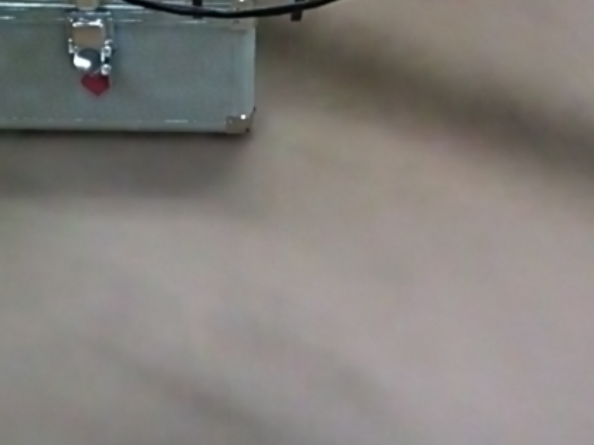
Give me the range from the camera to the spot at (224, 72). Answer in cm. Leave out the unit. 78.3
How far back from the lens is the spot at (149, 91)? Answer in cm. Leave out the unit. 79.2
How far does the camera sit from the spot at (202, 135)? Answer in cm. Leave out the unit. 82.8
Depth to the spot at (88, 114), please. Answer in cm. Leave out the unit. 80.6
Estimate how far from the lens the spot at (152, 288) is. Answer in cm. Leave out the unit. 70.0
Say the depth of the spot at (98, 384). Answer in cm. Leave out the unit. 63.8
